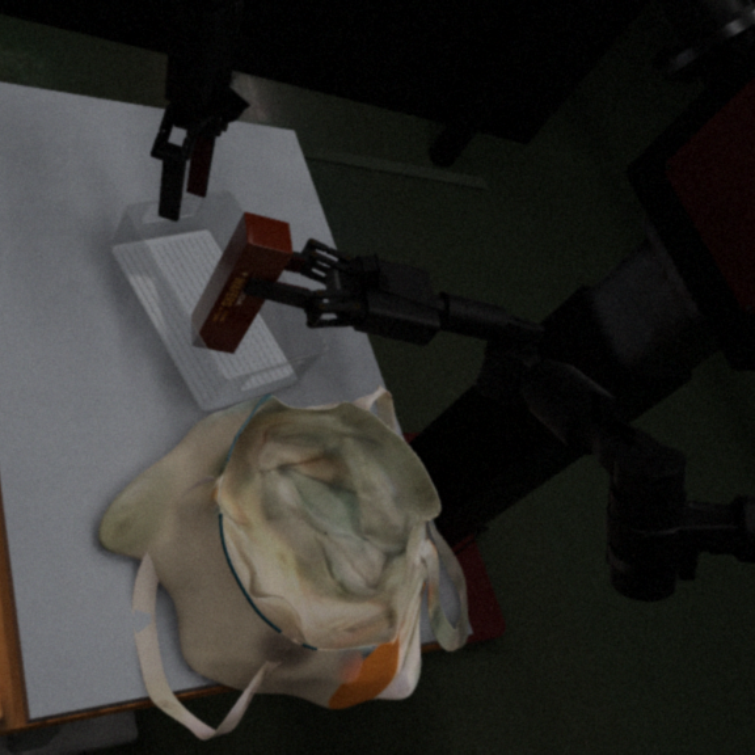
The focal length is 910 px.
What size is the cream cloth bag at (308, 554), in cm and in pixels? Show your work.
Actual size ~ 34.9 cm
Edges: (132, 611), (440, 513)
Size in the image = sqrt((440 - 132)**2 + (611 - 513)**2) = 323 px
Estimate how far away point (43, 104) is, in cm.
119.0
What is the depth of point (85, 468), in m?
0.940
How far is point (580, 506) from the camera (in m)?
2.207
